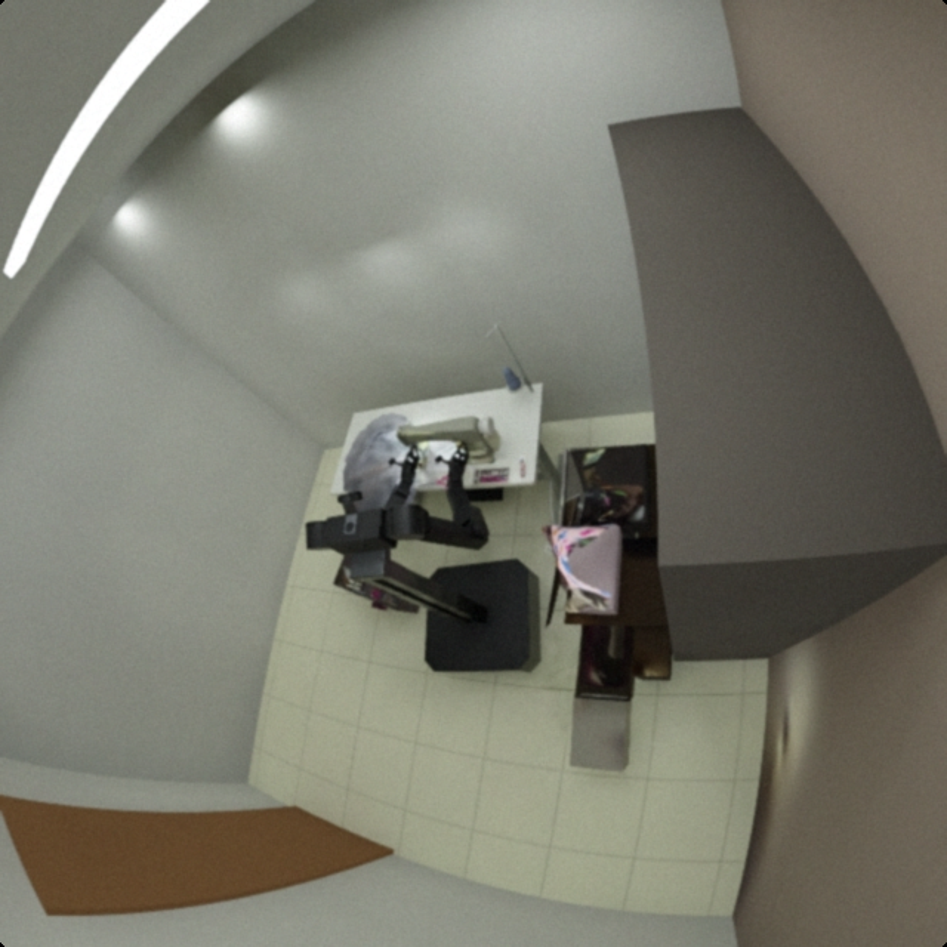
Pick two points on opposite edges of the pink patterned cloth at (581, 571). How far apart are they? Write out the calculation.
Actual span ≈ 34.8 cm
Opposite edges: (581, 526), (581, 612)
Span in pixels = 612 - 526 = 86 px
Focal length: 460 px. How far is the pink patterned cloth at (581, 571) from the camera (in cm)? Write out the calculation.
Depth = focal length · actual span / span in pixels = 460 · 34.8 / 86 = 186.1 cm
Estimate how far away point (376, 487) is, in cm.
236.0
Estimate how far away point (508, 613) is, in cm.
231.9
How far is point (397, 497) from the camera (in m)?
2.080
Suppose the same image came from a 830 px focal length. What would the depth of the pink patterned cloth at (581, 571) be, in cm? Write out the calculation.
Depth = focal length · actual span / span in pixels = 830 · 34.8 / 86 = 335.9 cm
